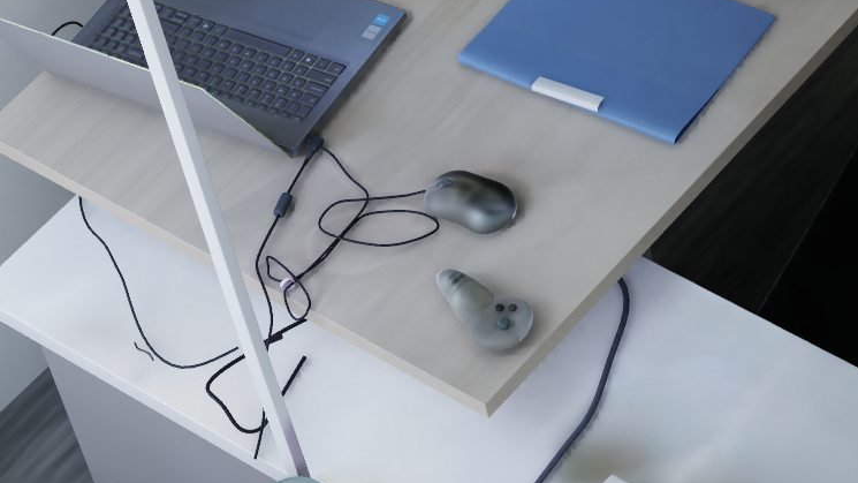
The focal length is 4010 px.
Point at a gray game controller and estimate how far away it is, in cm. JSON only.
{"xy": [476, 304], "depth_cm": 449.1}
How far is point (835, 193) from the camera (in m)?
5.133
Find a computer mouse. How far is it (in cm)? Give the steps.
Location: (464, 196)
Opposite edges: (461, 225), (481, 176)
Apparent size = √((481 − 461)² + (225 − 176)²) = 53 px
Actual size ≈ 6.3 cm
Depth = focal length × actual size / apparent size = 4010 × 6.3 / 53 = 476.7 cm
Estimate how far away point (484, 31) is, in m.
4.804
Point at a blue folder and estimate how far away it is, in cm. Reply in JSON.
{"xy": [597, 34], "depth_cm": 477.9}
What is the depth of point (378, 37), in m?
4.813
